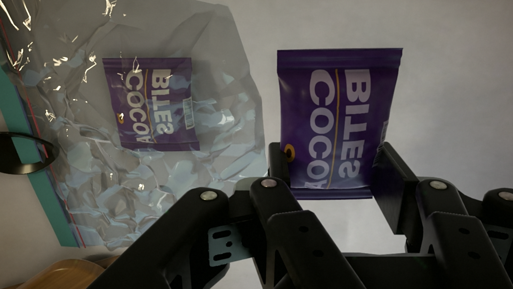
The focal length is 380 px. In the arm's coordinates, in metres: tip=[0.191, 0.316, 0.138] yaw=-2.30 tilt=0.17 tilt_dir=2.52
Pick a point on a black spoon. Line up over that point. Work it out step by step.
Black spoon: pixel (11, 158)
Going straight down, the gripper lands at: (306, 93)
Gap right in the image ≈ -0.182 m
Gap up in the image ≈ -0.045 m
Image right, in the arm's axes = (cos(yaw), sin(yaw)) = (cos(-2.30), sin(-2.30)) = (-0.666, -0.746)
Image up, in the arm's axes = (-sin(yaw), cos(yaw)) = (0.746, -0.666)
Move = gap right × image right + gap up × image up = -0.182 × (-0.666, -0.746) + (-0.045) × (0.746, -0.666) = (0.088, 0.166) m
New position = tip + move = (0.191, 0.316) + (0.088, 0.166) = (0.279, 0.482) m
Distance to move = √(0.088² + 0.166²) = 0.188 m
Lined up already (within 0.02 m)? 0.188 ≥ 0.02, so no
